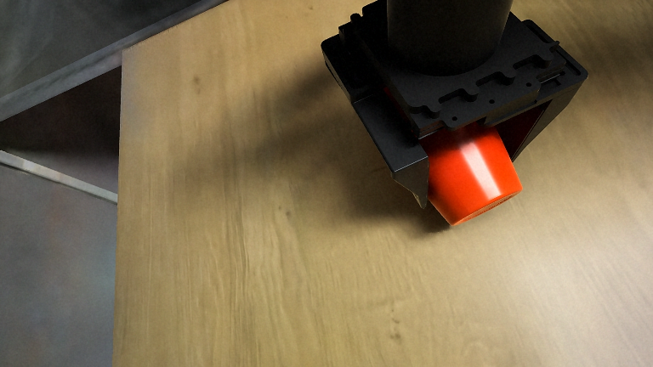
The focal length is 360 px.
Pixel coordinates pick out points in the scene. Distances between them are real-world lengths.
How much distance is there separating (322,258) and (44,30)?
613 mm

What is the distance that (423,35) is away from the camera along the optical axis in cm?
15.9

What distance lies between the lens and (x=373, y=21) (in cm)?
20.2

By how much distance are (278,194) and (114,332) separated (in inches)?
7.93

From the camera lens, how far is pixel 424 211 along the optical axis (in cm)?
28.5

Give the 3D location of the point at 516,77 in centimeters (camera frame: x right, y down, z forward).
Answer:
(9.4, -5.2, 17.6)

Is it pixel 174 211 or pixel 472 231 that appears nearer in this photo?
pixel 472 231

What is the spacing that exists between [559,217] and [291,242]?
0.206 meters

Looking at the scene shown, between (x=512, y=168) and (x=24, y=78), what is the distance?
0.676 m

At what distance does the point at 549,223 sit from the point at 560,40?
0.520ft

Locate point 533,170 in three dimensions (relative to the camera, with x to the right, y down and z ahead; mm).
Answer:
(157, -10, 270)

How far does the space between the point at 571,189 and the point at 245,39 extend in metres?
0.359

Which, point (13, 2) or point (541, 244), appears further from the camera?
point (13, 2)

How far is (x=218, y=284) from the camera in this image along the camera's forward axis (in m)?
0.319

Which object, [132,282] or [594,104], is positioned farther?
[132,282]

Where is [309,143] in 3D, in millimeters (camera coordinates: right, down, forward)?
(-16, -38, 340)

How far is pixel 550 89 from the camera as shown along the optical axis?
7.19 inches

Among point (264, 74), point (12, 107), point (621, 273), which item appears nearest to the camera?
point (621, 273)

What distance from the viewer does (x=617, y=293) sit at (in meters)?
0.229

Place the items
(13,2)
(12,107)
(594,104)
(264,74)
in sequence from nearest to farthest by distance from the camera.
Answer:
(594,104) → (264,74) → (12,107) → (13,2)

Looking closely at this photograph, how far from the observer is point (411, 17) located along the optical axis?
15.5 cm

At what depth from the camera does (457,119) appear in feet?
0.566

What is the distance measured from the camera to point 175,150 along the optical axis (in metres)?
0.390
